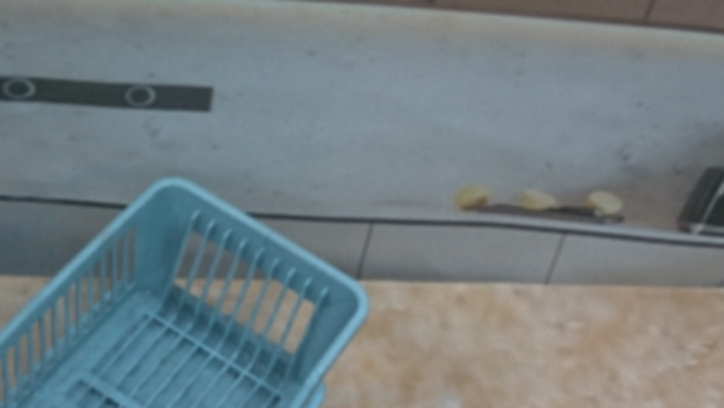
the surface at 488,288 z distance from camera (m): 1.98
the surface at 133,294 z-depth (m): 1.80
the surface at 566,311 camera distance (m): 1.98
